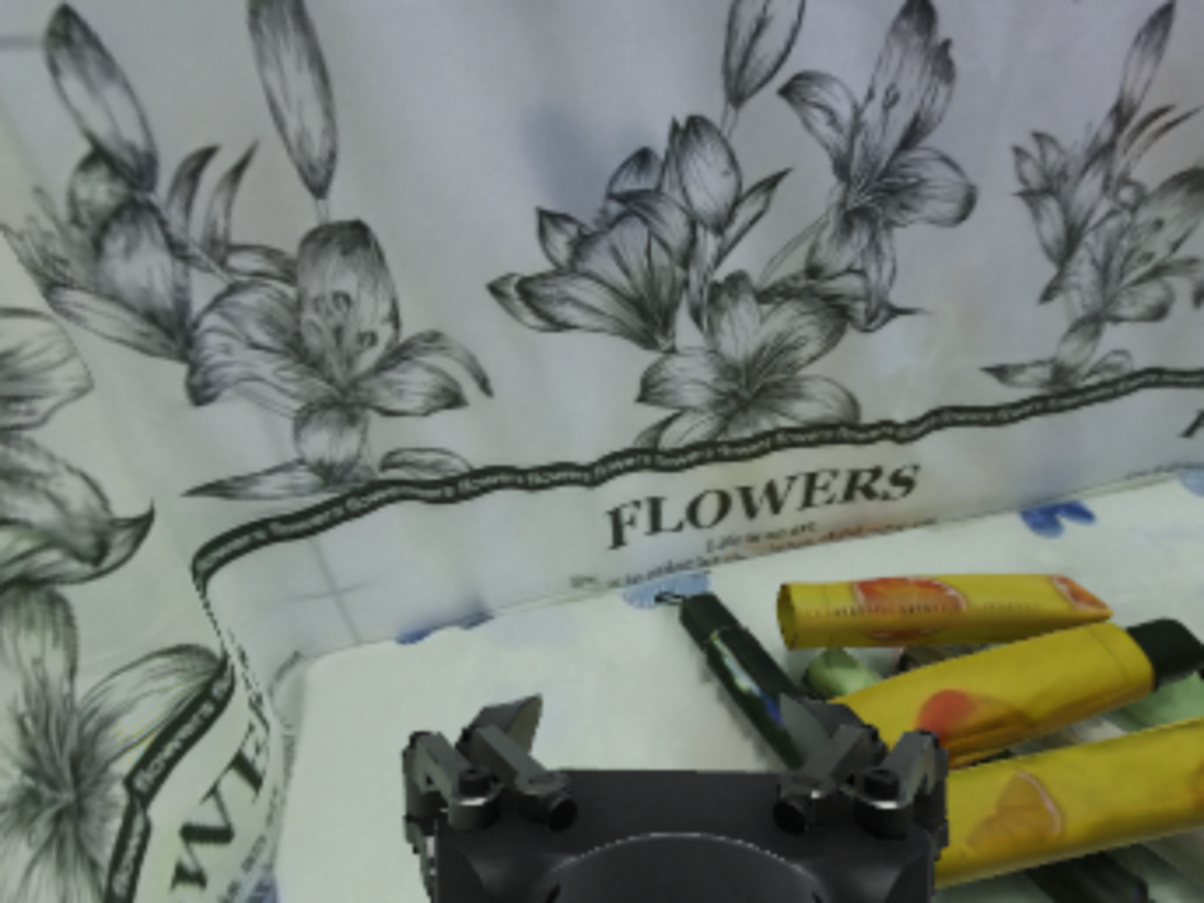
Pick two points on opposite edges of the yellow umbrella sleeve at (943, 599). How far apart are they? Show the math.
Physical size ≈ 4.7 cm
Opposite edges: (943, 574), (945, 643)
Size in pixels = √((945 − 943)² + (643 − 574)²) = 69 px
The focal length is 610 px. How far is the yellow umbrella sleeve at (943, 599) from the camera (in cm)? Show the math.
Distance from the camera = focal length × physical size ÷ size in pixels = 610 × 4.7 ÷ 69 = 41.6 cm
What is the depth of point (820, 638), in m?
0.42
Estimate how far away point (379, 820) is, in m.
0.41
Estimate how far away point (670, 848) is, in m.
0.09
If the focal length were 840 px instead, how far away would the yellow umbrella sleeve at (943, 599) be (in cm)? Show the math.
Distance from the camera = focal length × physical size ÷ size in pixels = 840 × 4.7 ÷ 69 = 57.2 cm
